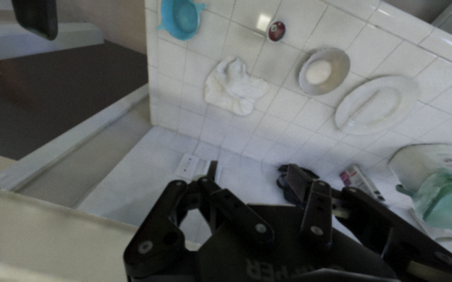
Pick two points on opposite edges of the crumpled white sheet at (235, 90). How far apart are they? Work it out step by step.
Actual size ≈ 19.2 cm
Edge pixels: (211, 71), (253, 105)
Size in pixels = √((253 - 211)² + (105 - 71)²) = 54 px
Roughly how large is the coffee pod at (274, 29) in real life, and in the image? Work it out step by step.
Actual size ≈ 4.9 cm
Edge pixels: (269, 24), (283, 38)
Size in pixels = √((283 - 269)² + (38 - 24)²) = 20 px
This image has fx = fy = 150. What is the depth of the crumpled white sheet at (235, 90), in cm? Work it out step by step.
Distance from the camera = focal length × actual size / size in pixels = 150 × 19.2 / 54 = 53.3 cm
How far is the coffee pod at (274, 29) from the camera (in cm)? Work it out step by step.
Distance from the camera = focal length × actual size / size in pixels = 150 × 4.9 / 20 = 36.8 cm
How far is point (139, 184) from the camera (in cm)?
48.4
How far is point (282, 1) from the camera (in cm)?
36.9
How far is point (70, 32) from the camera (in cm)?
108.8
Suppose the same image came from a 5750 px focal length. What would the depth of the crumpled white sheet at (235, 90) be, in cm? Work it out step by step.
Distance from the camera = focal length × actual size / size in pixels = 5750 × 19.2 / 54 = 2044.4 cm
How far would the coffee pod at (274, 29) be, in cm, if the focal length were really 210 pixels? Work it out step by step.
Distance from the camera = focal length × actual size / size in pixels = 210 × 4.9 / 20 = 51.5 cm
